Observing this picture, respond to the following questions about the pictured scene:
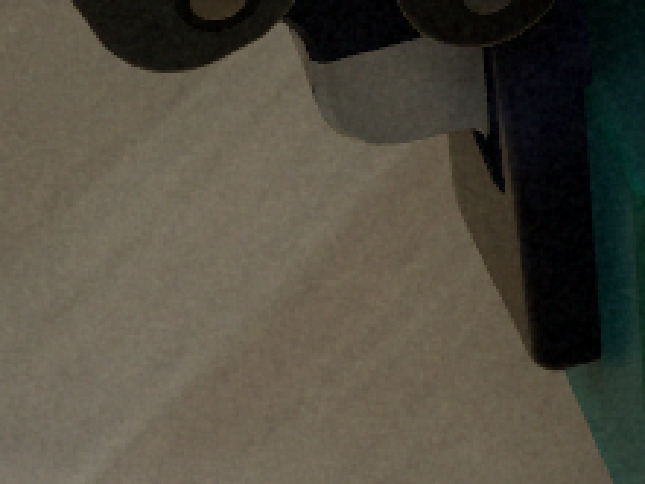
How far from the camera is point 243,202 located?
336mm

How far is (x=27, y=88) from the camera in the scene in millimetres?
354

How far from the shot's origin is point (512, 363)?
31.4cm

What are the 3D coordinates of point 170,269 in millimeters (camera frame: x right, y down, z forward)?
(-16, 3, 330)

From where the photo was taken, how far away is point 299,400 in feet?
1.03

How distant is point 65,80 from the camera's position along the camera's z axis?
13.94 inches

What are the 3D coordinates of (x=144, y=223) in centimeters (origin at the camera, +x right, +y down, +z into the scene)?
(-1.9, -0.2, 33.6)

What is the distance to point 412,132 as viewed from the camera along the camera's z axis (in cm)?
22.8

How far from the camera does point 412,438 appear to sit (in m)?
0.31

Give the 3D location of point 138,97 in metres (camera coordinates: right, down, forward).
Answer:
(-0.020, -0.016, 0.350)

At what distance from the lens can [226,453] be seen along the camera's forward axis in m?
0.31

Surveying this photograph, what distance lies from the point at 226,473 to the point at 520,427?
0.095 feet

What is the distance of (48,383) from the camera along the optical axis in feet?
1.05
